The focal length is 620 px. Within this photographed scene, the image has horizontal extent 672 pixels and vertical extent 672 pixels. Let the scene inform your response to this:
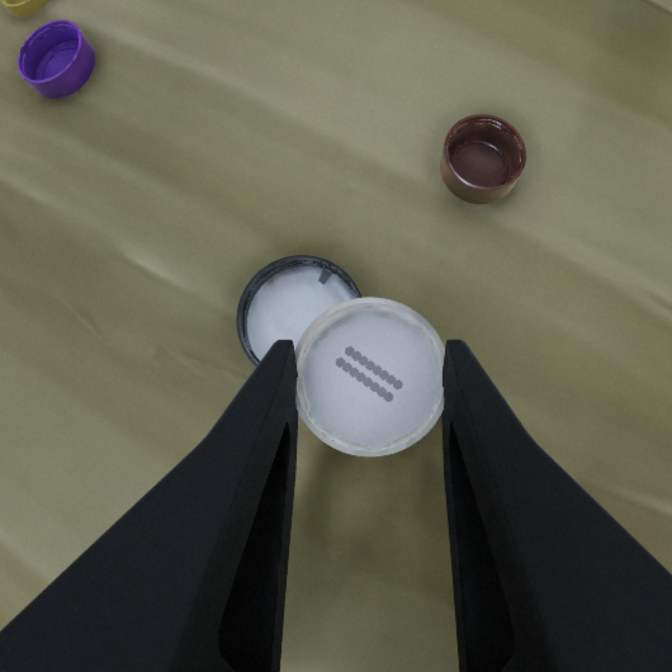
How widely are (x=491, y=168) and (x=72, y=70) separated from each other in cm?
17.3

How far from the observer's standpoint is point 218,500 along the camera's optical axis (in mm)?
70

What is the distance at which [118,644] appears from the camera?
1.96 inches

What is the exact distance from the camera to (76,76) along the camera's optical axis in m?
0.226

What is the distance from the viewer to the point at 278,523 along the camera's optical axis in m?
0.101

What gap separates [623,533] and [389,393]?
0.068m

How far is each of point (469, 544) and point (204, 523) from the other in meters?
0.051

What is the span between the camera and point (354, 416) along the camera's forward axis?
0.124 metres

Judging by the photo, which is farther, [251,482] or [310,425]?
[310,425]

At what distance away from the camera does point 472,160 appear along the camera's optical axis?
8.59 inches

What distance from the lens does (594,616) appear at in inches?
1.99

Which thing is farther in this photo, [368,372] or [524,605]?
[368,372]

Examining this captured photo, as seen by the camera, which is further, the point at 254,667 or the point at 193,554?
the point at 254,667

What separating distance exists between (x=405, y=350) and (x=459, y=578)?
0.048 metres

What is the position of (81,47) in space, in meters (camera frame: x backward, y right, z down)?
(-0.220, -0.107, -0.116)

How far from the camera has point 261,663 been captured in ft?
0.302

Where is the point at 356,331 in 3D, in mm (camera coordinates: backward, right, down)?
(-126, 4, -1)

